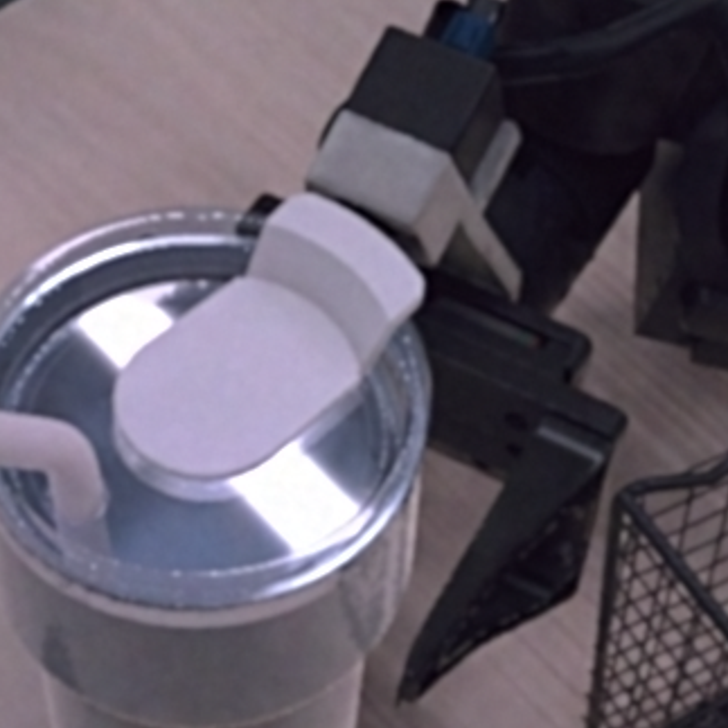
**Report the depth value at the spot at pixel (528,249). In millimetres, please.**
642 mm

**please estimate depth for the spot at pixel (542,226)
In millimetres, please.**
648 mm

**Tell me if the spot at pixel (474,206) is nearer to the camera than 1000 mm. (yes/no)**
yes

